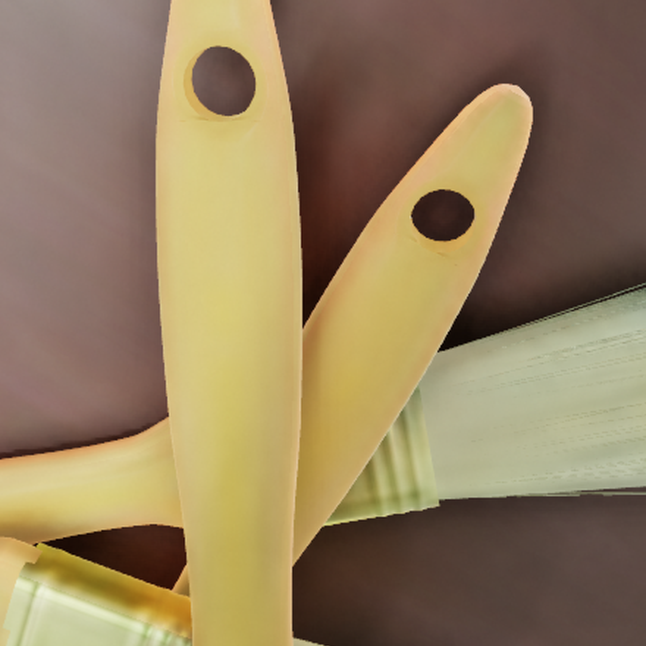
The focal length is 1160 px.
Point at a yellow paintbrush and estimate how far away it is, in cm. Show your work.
Pixel: (250, 334)
Edge pixels: (161, 332), (302, 328)
Size in pixels = √((302 - 161)² + (332 - 328)²) = 141 px
Actual size ≈ 1.6 cm
Depth = focal length × actual size / size in pixels = 1160 × 1.6 / 141 = 13.2 cm
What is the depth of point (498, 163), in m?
0.133
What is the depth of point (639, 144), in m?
0.154
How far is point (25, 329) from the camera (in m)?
0.161
